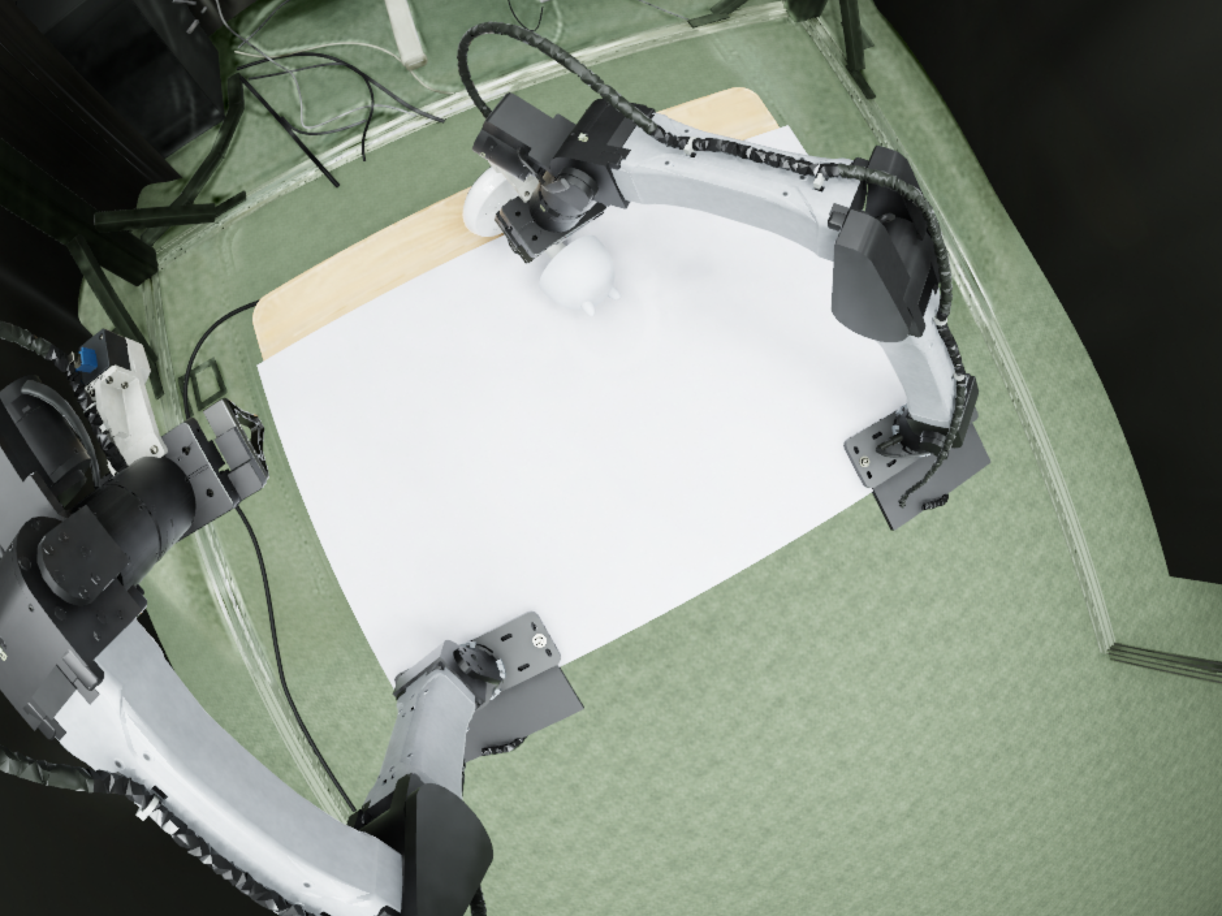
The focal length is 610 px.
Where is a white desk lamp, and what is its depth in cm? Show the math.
Pixel: (583, 266)
Endpoints: (540, 289), (614, 269)
Apparent span = sqrt((614 - 540)^2 + (289 - 269)^2) = 77 px
True span ≈ 8.8 cm
Depth = focal length * true span / apparent span = 610 * 8.8 / 77 = 69.7 cm
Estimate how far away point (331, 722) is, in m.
1.054
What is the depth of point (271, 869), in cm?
16.3
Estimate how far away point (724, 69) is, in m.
1.488
